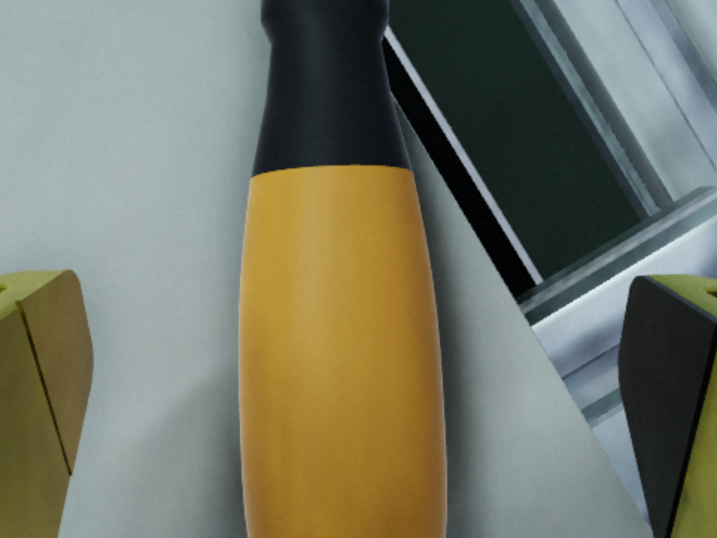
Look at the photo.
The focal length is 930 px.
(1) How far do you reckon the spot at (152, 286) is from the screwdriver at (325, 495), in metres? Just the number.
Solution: 0.04
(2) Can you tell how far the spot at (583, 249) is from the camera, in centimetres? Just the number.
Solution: 89
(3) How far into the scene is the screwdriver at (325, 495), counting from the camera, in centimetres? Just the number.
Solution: 10
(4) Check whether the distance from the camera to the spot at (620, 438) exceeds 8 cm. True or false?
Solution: True
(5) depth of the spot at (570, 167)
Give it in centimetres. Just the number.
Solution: 89
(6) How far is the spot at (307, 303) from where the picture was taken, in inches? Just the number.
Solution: 4
